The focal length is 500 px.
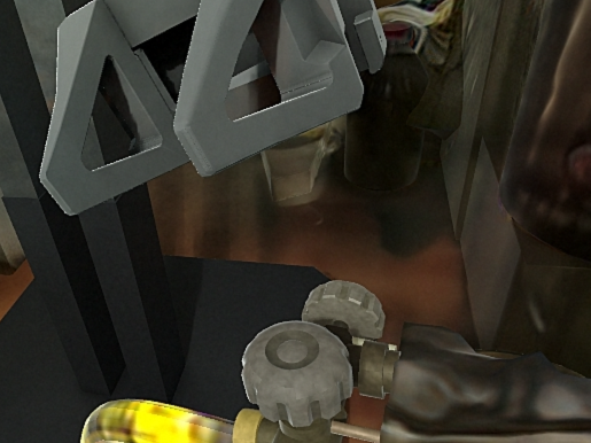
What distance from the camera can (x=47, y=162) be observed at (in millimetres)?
126

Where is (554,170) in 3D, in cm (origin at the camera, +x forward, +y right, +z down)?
(87.3, 37.2, -7.6)

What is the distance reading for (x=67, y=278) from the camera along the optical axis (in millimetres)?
571

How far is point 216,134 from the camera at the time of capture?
4.56 inches

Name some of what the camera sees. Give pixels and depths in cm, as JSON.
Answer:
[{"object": "gas hose", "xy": [103, 429], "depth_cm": 16.7}]

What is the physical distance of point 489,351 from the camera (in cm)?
73.8

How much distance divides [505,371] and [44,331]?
0.828m

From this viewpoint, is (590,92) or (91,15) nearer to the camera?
(91,15)

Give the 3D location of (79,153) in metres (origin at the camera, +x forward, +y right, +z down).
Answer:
(0.137, -0.063, -0.020)

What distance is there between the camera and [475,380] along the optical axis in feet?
0.560

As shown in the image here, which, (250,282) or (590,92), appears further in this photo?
(250,282)

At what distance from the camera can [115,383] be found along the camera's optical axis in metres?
0.718

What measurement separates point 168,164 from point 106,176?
0.038 meters

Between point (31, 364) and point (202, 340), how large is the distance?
11.25 inches

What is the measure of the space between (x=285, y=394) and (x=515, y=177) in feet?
3.001

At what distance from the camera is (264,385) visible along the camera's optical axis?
127 millimetres

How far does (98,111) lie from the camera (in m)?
0.455

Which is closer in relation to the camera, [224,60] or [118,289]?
[224,60]
